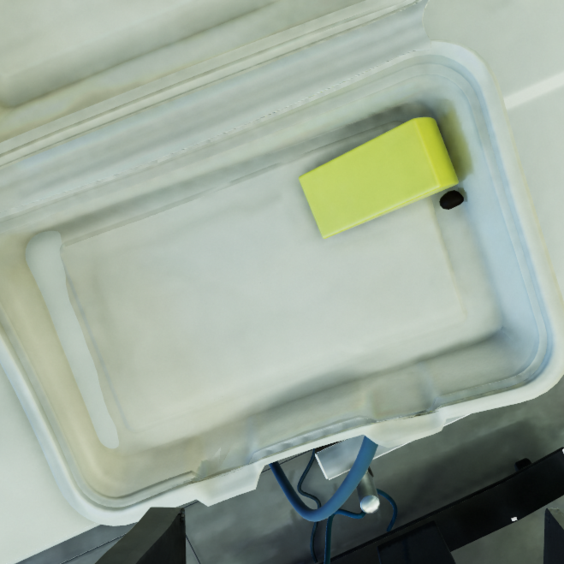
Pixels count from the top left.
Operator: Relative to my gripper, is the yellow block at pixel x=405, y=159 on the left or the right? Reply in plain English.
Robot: From the hand's current position, the yellow block at pixel x=405, y=159 is to the right.
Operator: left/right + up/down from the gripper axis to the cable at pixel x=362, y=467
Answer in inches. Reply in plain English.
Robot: In gripper coordinates, pointing the fingers straight at the cable at pixel x=362, y=467 calls for a shift of 0.2 inches left and 1.7 inches down.
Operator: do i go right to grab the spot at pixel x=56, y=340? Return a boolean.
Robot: False
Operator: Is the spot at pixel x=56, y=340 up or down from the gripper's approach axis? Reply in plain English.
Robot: To aim directly at the spot at pixel x=56, y=340, the end effector must shift, in its own frame, up.
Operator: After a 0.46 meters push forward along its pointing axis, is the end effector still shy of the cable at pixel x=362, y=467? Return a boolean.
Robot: False
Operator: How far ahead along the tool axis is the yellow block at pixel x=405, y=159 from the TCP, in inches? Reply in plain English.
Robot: The gripper's remaining advance to be level with the yellow block at pixel x=405, y=159 is 4.5 inches.
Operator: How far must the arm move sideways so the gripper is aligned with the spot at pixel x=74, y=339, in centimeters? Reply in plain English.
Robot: The lateral shift required before the jaws line up with the spot at pixel x=74, y=339 is 13.6 centimeters left.
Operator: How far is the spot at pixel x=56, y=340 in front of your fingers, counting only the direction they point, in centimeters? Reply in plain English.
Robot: The forward distance from the fingertips along the gripper's axis to the spot at pixel x=56, y=340 is 14.6 centimeters.
